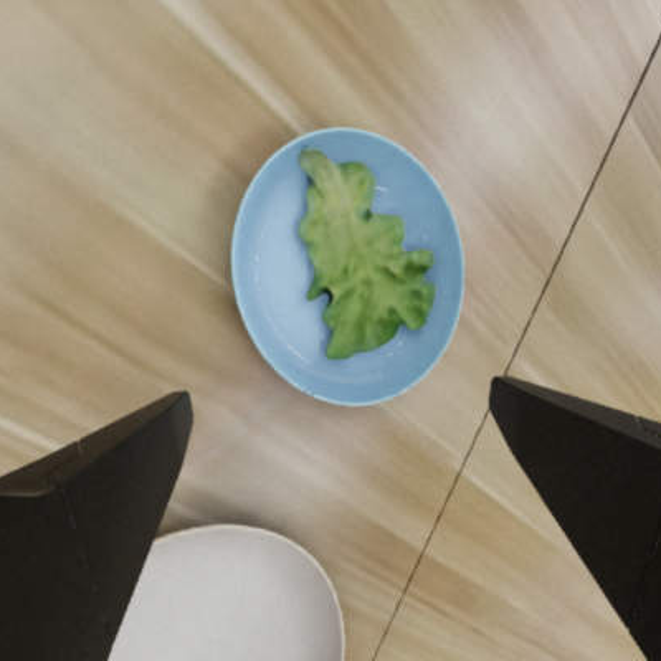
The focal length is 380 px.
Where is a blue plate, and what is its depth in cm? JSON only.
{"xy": [286, 334], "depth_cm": 28.0}
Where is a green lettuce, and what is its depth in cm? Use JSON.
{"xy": [370, 261], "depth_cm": 29.4}
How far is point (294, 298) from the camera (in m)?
0.282
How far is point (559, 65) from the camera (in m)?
0.417
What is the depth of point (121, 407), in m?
0.238
